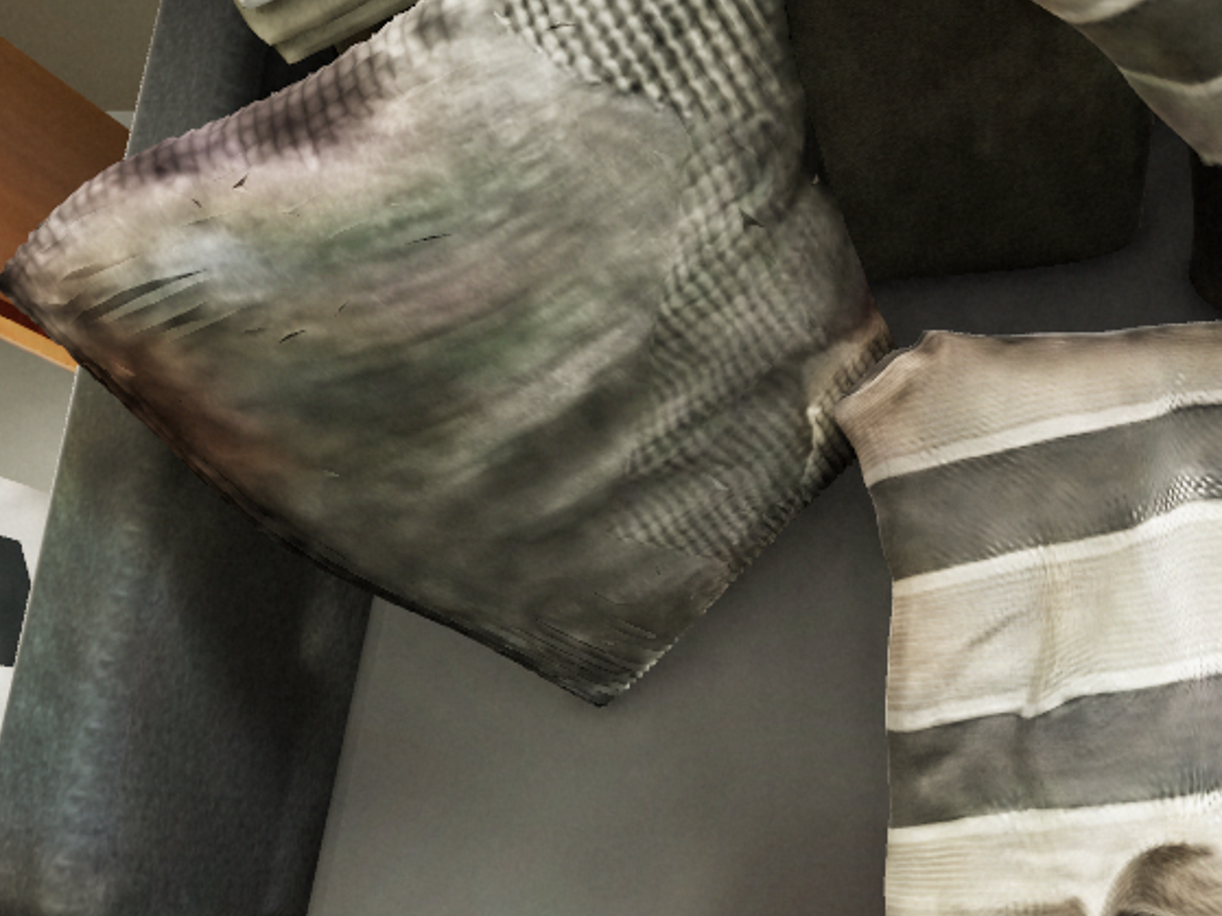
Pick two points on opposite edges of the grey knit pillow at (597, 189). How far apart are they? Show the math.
True span ≈ 48.1 cm
Edge pixels: (261, 530), (784, 0)
Span in pixels = sqrt((784 - 261)^2 + (530 - 0)^2) = 745 px
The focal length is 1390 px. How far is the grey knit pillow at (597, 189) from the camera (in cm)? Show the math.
Distance from the camera = focal length * true span / span in pixels = 1390 * 48.1 / 745 = 89.7 cm
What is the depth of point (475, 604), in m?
0.966
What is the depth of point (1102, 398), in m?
0.868
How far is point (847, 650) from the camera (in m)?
1.077
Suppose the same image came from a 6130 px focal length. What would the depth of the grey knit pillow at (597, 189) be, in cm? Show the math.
Distance from the camera = focal length * true span / span in pixels = 6130 * 48.1 / 745 = 395.8 cm
